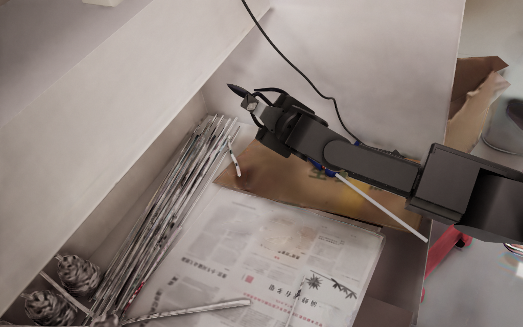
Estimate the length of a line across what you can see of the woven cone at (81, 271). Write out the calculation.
Actual span ≈ 7.7 cm
Edge pixels: (59, 277), (99, 268)
Span in the image = sqrt((99 - 59)^2 + (277 - 268)^2) = 41 px
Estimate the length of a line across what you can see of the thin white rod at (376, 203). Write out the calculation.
Actual span ≈ 23.3 cm
Edge pixels: (335, 173), (427, 241)
Span in the image = sqrt((427 - 335)^2 + (241 - 173)^2) = 114 px
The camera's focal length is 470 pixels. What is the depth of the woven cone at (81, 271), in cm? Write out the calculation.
Distance from the camera = focal length * actual span / span in the image = 470 * 7.7 / 41 = 88.3 cm
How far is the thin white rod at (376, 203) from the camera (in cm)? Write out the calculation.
Distance from the camera = focal length * actual span / span in the image = 470 * 23.3 / 114 = 96.1 cm
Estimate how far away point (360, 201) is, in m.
0.941
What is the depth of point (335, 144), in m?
0.746
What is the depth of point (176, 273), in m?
0.917
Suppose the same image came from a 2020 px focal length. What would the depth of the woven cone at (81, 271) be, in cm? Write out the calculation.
Distance from the camera = focal length * actual span / span in the image = 2020 * 7.7 / 41 = 379.4 cm
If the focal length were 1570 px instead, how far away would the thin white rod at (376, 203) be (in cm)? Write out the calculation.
Distance from the camera = focal length * actual span / span in the image = 1570 * 23.3 / 114 = 320.9 cm
